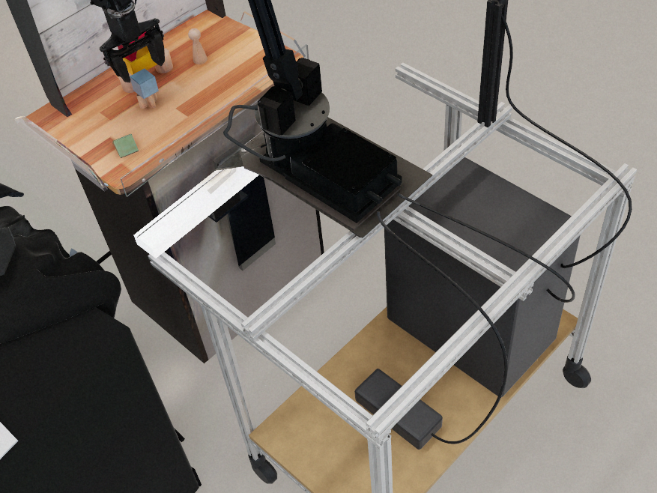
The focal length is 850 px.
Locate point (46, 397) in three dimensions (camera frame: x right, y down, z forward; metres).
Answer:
(-0.362, 0.193, 1.088)

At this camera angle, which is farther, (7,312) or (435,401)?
(435,401)

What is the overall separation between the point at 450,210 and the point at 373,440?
1.365 feet

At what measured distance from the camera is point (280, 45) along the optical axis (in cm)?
108.3

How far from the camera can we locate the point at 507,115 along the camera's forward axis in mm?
1296

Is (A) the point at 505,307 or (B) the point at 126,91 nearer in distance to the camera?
(A) the point at 505,307

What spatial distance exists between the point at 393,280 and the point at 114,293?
1.512ft

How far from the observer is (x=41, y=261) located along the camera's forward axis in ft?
3.828

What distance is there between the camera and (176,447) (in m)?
1.383

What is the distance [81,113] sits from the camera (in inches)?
53.89

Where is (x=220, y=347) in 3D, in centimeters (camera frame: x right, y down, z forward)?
(-15.1, 14.1, 119.1)

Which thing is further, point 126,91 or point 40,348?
point 126,91

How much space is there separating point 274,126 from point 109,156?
1.040 feet

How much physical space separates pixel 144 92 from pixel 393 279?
497mm

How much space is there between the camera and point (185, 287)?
44.76 inches

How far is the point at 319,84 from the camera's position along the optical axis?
1.166 metres

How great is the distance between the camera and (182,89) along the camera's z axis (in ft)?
4.558

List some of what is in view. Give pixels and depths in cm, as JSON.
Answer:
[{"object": "blue cube", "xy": [147, 88], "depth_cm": 133.1}]
